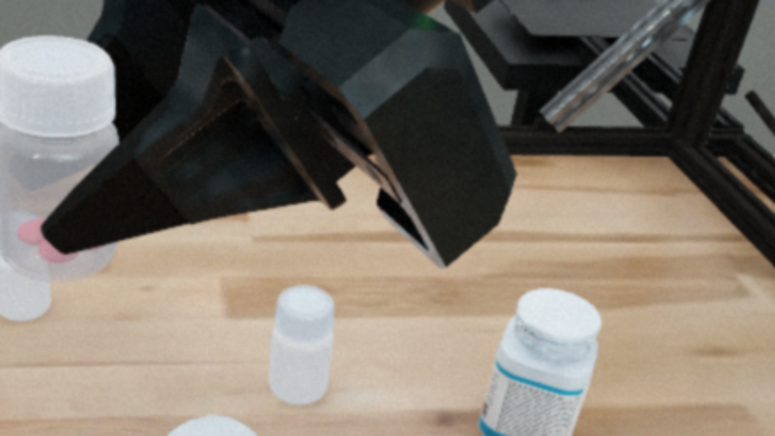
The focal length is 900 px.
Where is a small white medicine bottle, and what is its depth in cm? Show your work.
Pixel: (294, 376)
Opposite edges: (270, 363), (328, 369)
Size in pixels = √((328 − 270)² + (369 − 363)²) = 58 px
Actual size ≈ 3.2 cm
Distance = focal length × actual size / size in pixels = 900 × 3.2 / 58 = 49.7 cm
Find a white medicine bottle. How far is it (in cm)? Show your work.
Pixel: (530, 411)
Opposite edges: (490, 378), (581, 403)
Size in pixels = √((581 − 490)² + (403 − 378)²) = 94 px
Actual size ≈ 4.7 cm
Distance = focal length × actual size / size in pixels = 900 × 4.7 / 94 = 45.0 cm
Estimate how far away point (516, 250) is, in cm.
65.6
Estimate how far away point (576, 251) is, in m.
0.66
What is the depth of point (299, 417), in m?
0.50
